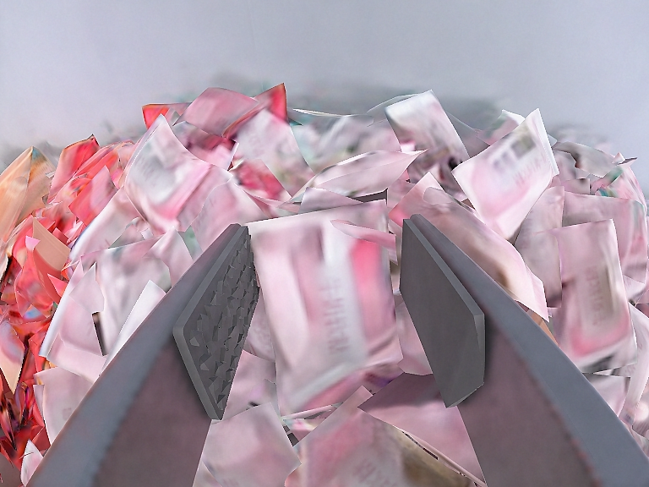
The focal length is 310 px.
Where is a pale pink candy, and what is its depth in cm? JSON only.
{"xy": [324, 313], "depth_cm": 8.8}
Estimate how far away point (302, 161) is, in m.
0.134
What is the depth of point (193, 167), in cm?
11.6
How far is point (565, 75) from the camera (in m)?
0.141
